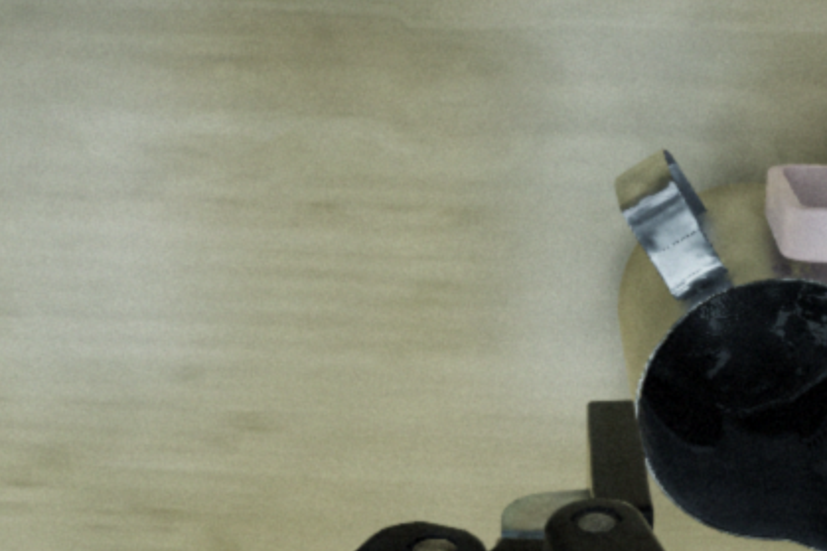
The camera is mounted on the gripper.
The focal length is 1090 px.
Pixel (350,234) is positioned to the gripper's left.
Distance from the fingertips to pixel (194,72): 22 cm.
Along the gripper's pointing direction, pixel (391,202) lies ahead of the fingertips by 17 cm.
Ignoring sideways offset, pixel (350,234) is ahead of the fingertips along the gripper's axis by 17 cm.
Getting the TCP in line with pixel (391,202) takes 8 cm left and 0 cm up.
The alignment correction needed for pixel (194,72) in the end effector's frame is 14 cm left and 4 cm up.
